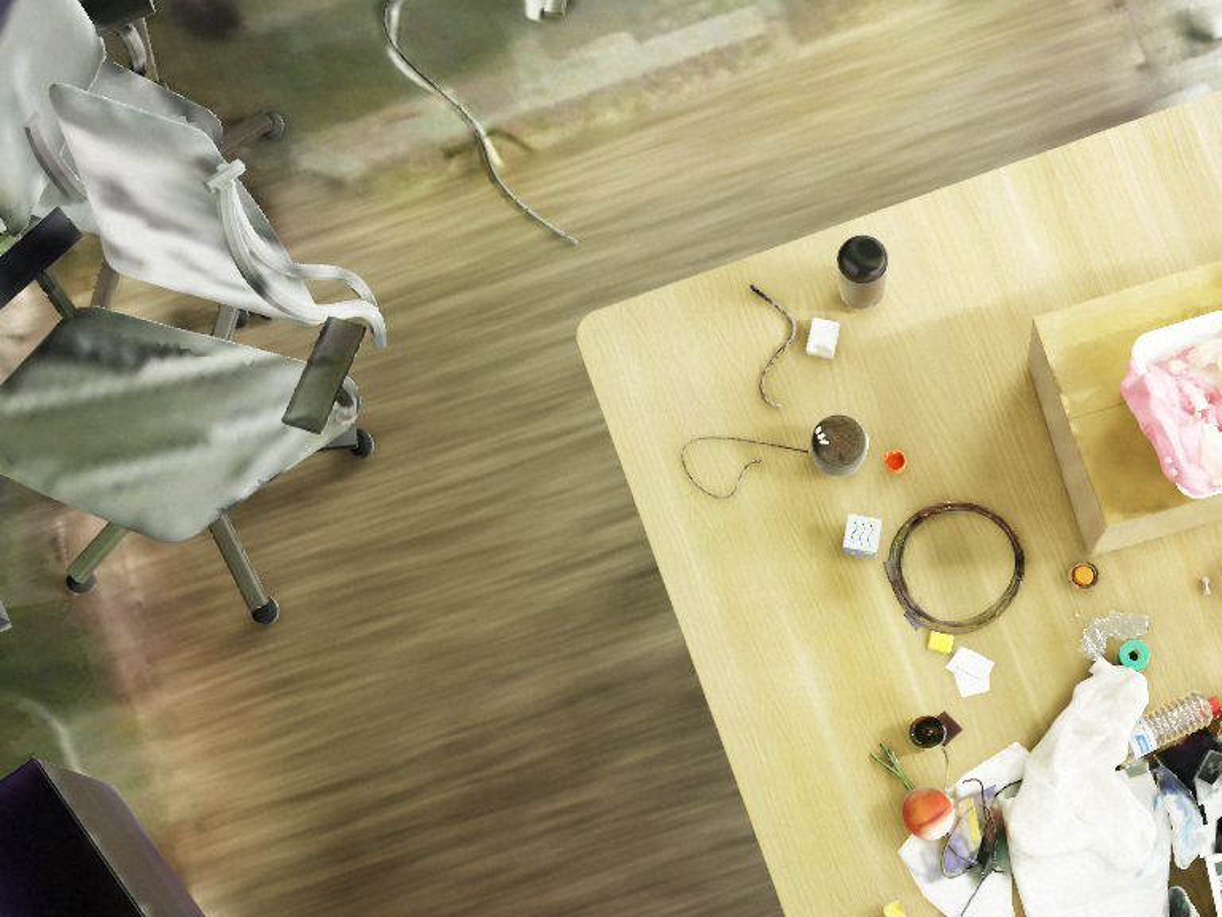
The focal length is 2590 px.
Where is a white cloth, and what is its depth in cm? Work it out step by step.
Position in the image: (1062, 780)
Edge pixels: (1082, 681), (1082, 849)
Span in the image = 849 - 681 = 168 px
Real span ≈ 27.0 cm
Distance = focal length · real span / span in the image = 2590 · 27.0 / 168 = 416.2 cm
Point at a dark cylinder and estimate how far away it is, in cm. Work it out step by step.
Position in the image: (863, 261)
Edge pixels: (838, 272), (887, 272)
Span in the image = 887 - 838 = 49 px
Real span ≈ 7.9 cm
Distance = focal length · real span / span in the image = 2590 · 7.9 / 49 = 417.6 cm
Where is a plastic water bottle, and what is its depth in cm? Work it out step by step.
Position in the image: (1162, 726)
Edge pixels: (1126, 742), (1209, 703)
Span in the image = √((1209 - 1126)² + (742 - 703)²) = 92 px
Real span ≈ 14.5 cm
Distance = focal length · real span / span in the image = 2590 · 14.5 / 92 = 408.2 cm
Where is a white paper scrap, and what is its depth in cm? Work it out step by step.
Position in the image: (972, 682)
Edge pixels: (948, 662), (988, 686)
Span in the image = √((988 - 948)² + (686 - 662)²) = 47 px
Real span ≈ 7.4 cm
Distance = focal length · real span / span in the image = 2590 · 7.4 / 47 = 407.8 cm
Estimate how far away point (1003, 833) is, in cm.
415.8
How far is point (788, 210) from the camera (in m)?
5.167
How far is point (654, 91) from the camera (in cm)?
525.2
